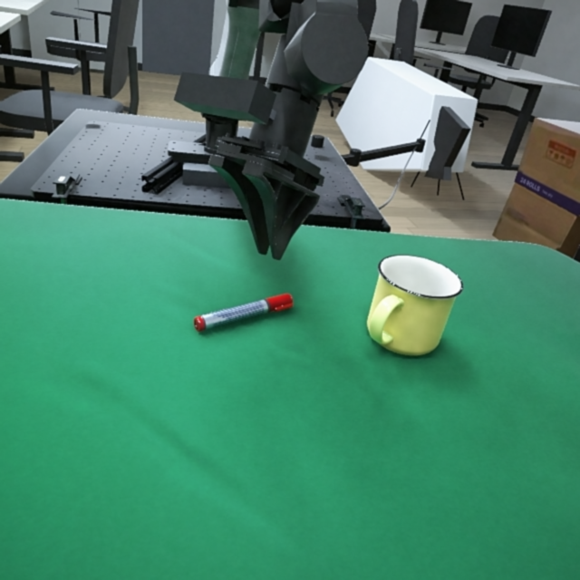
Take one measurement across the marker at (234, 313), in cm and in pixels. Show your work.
True size ≈ 9.3 cm
Edges: (194, 325), (269, 304)
Size in pixels = √((269 − 194)² + (325 − 304)²) = 78 px
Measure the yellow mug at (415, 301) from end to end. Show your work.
True size ≈ 12.0 cm
Edges: (405, 355), (424, 258)
Size in pixels = √((424 − 405)² + (355 − 258)²) = 99 px
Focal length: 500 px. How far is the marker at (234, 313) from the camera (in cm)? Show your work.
Distance = focal length × true size / size in pixels = 500 × 9.3 / 78 = 59.6 cm
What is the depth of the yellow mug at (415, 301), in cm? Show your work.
Distance = focal length × true size / size in pixels = 500 × 12.0 / 99 = 60.6 cm
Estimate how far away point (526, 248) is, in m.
0.904
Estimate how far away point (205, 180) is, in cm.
94.1
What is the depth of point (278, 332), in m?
0.582
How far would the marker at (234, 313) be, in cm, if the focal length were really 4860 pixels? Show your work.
Distance = focal length × true size / size in pixels = 4860 × 9.3 / 78 = 579.5 cm
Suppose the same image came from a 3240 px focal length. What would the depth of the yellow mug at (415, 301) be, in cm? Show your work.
Distance = focal length × true size / size in pixels = 3240 × 12.0 / 99 = 392.7 cm
